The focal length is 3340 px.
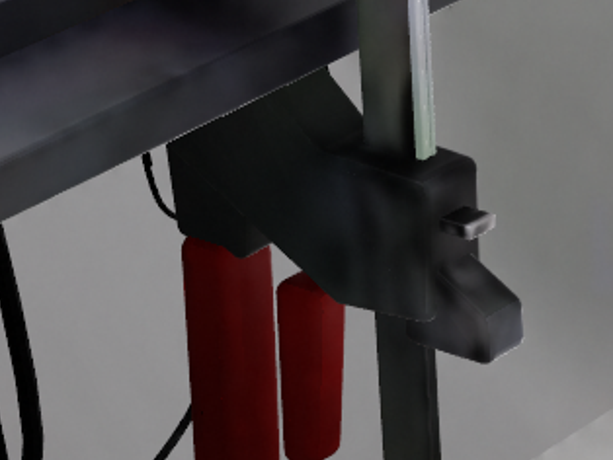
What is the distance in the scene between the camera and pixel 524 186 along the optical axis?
1495mm

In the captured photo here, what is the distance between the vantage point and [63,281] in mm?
1747

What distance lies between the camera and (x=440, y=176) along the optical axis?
739mm

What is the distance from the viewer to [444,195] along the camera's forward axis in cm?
74.0

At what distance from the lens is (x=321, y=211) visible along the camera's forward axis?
758 millimetres

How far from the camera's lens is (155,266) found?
5.549 ft

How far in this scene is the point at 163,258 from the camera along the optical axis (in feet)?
5.528
